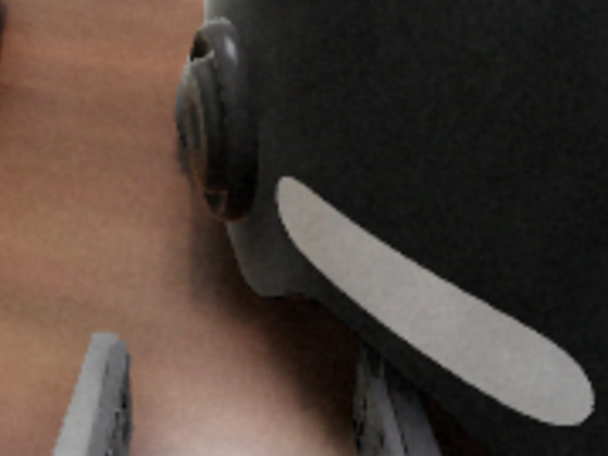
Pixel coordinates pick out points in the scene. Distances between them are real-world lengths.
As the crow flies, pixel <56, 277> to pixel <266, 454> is 0.066 m.
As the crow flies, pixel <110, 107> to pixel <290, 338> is 0.102 m.
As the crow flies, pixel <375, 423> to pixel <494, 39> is 0.067 m.
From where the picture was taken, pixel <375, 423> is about 0.118 m away.
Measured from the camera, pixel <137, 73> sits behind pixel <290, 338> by 0.067 m.
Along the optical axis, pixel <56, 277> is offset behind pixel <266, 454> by 0.023 m.
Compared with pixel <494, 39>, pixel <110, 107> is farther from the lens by 0.126 m.
